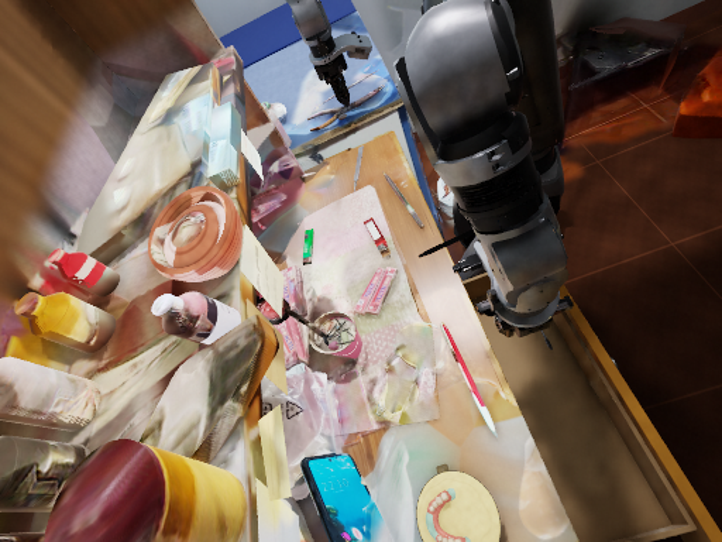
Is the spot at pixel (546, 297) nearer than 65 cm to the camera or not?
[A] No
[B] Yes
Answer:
B
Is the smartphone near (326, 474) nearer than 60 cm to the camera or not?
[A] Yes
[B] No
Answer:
A
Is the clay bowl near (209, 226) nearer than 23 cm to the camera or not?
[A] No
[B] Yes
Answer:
A
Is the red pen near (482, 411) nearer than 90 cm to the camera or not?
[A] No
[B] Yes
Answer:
B
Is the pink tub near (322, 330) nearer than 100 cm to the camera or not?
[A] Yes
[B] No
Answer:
A
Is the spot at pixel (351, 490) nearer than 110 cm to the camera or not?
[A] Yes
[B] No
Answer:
A
